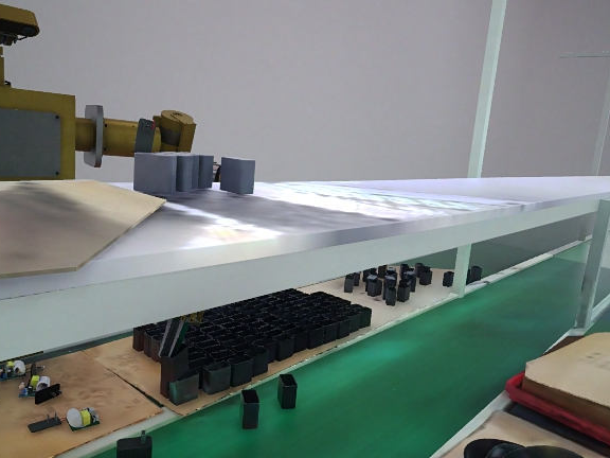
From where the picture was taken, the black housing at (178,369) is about 952 millimetres away.
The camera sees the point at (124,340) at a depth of 1264 millimetres.
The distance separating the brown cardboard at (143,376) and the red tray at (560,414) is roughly 885 millimetres.
